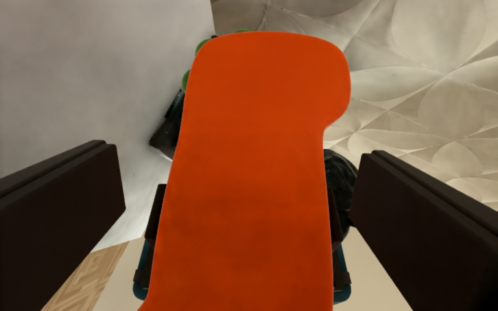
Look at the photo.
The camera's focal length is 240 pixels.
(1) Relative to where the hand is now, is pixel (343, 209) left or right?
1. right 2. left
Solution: 1
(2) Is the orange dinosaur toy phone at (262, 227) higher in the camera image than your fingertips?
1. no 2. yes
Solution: 1
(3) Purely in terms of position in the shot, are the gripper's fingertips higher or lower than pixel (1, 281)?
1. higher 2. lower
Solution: 1
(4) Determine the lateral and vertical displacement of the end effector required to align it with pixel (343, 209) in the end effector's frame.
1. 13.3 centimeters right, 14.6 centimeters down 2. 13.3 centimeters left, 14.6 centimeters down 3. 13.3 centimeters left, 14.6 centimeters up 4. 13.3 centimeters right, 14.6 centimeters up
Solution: 1
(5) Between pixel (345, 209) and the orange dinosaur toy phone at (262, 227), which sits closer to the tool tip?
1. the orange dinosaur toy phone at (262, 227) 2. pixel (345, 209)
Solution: 1
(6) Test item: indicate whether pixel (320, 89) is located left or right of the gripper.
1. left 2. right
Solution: 2
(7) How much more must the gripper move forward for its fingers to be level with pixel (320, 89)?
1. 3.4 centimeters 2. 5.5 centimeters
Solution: 1
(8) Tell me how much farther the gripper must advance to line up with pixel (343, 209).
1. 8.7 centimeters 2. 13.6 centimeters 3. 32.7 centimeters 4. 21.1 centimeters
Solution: 4
